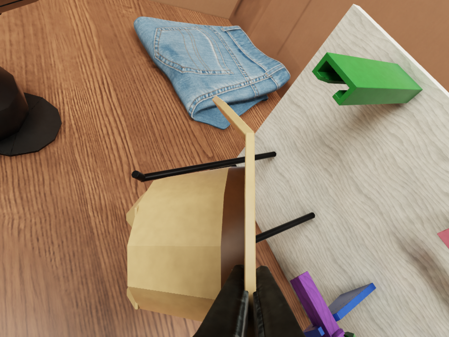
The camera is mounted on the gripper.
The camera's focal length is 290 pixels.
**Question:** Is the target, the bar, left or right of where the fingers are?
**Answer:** right

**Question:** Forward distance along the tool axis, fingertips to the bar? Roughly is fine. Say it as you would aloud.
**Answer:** four inches

